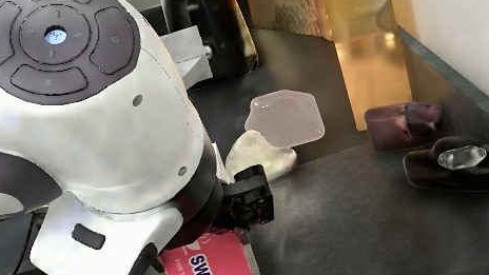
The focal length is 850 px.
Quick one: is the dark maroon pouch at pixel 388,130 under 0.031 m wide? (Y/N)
N
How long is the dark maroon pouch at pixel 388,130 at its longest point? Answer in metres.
0.102
